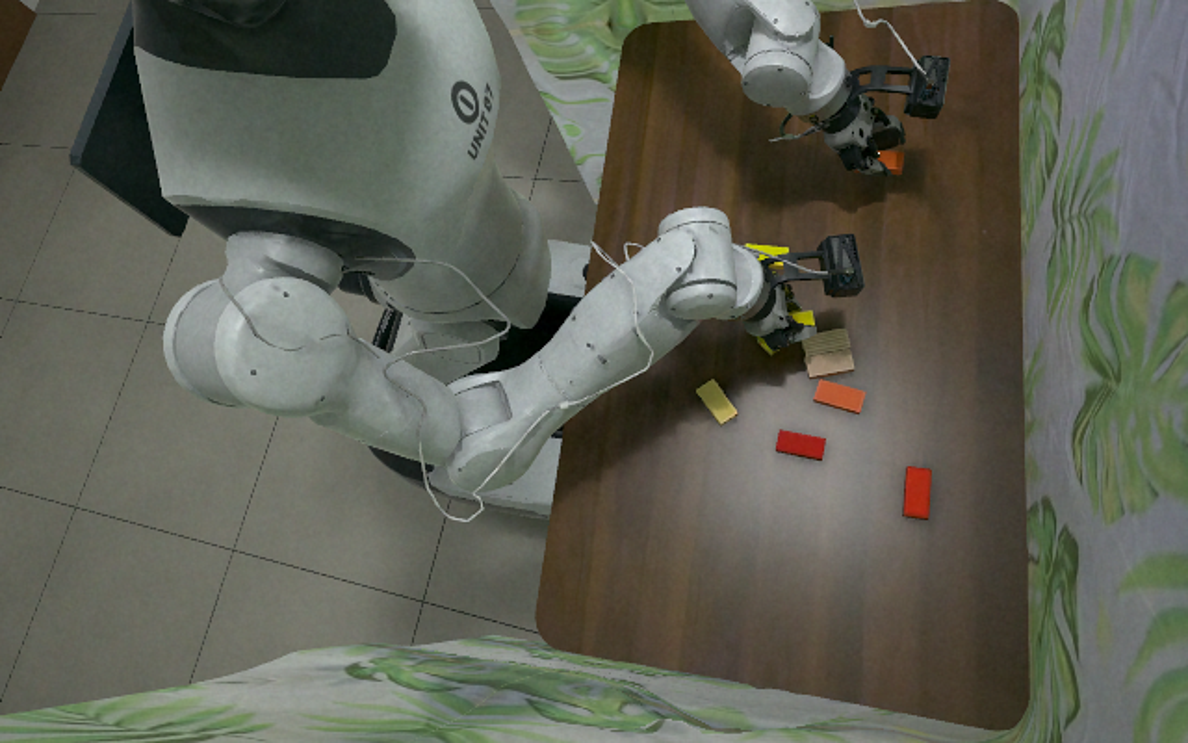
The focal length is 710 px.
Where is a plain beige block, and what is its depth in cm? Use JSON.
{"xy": [832, 359], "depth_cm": 95.7}
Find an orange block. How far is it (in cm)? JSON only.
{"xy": [836, 398], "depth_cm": 94.1}
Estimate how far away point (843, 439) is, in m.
0.94
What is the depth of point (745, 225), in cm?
106.1
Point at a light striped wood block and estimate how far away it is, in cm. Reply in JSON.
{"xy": [826, 346], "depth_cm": 96.4}
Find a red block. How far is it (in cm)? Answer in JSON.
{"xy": [802, 443], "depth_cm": 93.6}
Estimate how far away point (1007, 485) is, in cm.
87.5
